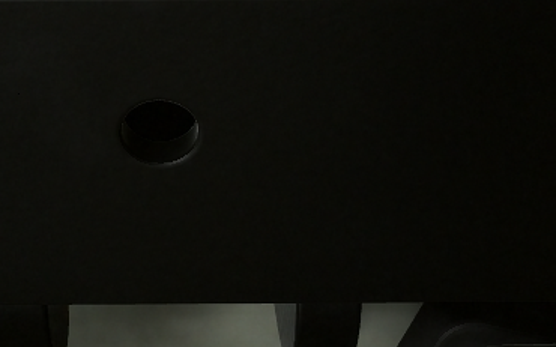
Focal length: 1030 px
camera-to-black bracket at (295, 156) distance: 7.9 centimeters
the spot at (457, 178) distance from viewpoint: 8.2 centimeters
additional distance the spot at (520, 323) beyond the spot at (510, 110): 5.5 centimeters
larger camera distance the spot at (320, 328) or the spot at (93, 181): the spot at (320, 328)
